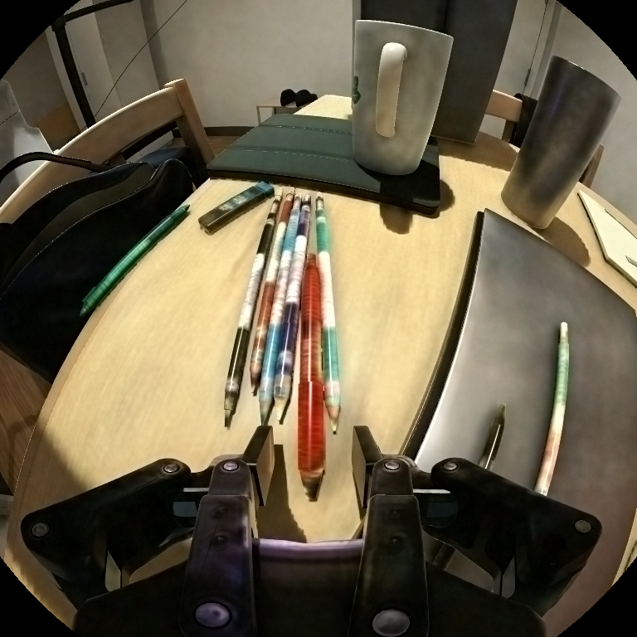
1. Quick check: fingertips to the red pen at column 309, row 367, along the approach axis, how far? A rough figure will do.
2 cm
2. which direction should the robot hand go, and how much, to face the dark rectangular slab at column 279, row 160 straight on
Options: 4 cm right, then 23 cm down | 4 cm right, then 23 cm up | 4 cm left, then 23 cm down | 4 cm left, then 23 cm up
4 cm left, then 23 cm up
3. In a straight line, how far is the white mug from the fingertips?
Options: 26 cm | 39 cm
26 cm
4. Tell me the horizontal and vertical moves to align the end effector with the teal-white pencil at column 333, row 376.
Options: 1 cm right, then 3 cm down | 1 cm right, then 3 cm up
1 cm right, then 3 cm up
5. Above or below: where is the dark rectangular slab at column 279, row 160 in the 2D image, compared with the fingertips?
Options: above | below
above
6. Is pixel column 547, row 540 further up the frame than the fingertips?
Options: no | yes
no
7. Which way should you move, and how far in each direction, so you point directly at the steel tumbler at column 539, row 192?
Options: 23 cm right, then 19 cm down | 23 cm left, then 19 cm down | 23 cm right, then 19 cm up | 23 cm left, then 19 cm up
23 cm right, then 19 cm up
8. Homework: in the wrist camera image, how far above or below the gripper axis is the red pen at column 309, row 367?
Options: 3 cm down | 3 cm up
3 cm up
